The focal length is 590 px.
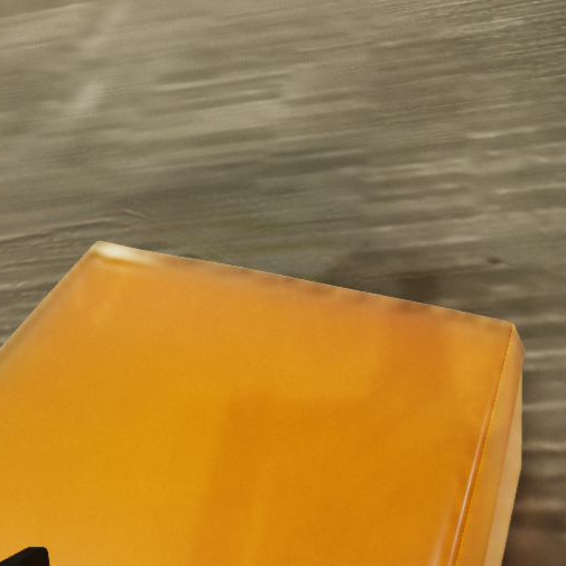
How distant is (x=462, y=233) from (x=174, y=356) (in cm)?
30.0

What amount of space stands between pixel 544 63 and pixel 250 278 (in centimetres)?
50.8

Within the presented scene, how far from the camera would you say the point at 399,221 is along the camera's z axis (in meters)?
0.533

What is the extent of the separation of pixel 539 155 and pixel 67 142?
0.590 m

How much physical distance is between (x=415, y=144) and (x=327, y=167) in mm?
96

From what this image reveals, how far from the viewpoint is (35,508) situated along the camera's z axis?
0.270 m

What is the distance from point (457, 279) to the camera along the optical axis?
47.2cm

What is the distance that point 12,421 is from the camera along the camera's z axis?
30.3 cm

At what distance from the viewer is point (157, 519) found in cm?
24.9

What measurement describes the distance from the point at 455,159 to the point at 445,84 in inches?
5.50

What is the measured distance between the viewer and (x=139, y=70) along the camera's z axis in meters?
0.887

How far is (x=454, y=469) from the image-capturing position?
221mm

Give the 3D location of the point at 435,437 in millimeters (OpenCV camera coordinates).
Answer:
(60, 59, 230)

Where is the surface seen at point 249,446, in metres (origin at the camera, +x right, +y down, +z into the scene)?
(-0.011, 0.064, 0.255)

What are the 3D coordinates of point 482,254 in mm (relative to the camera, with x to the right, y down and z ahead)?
(170, -24, 479)

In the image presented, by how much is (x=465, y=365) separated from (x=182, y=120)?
1.983ft

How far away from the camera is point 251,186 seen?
631 millimetres

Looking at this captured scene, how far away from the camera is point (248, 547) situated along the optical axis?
231 millimetres
